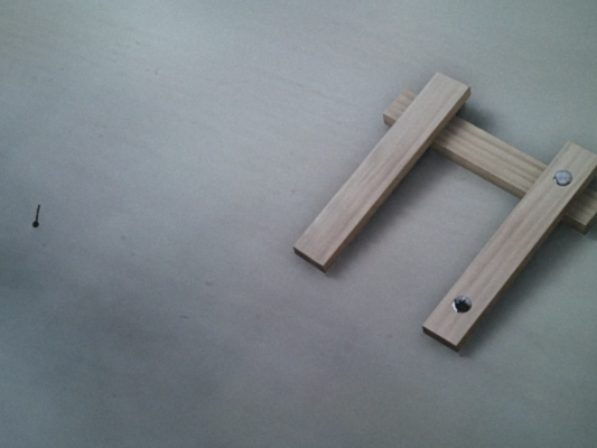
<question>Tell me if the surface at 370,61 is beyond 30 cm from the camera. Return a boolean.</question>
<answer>true</answer>
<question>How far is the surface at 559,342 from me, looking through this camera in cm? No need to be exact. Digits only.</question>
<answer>69</answer>
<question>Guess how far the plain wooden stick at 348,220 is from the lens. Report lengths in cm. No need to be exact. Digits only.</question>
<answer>73</answer>
